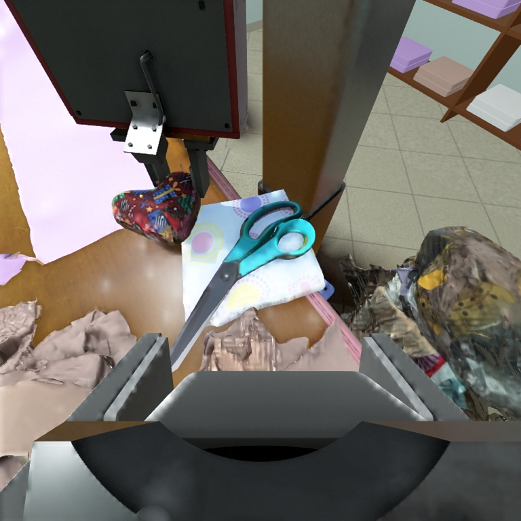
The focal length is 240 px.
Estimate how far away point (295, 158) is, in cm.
44.0
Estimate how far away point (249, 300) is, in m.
0.245
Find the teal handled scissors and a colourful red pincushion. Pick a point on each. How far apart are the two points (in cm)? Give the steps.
Teal handled scissors: at (252, 254), depth ≈ 25.9 cm
Colourful red pincushion: at (167, 224), depth ≈ 23.6 cm
Gap across the image ≈ 8.9 cm
Depth gap = 25.9 - 23.6 = 2.3 cm
Distance = √(gap across the image² + depth gap²) = √(8.9² + 2.3²) = 9.2 cm
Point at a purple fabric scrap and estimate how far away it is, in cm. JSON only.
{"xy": [9, 267], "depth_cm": 28.3}
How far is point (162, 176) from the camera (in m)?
0.266
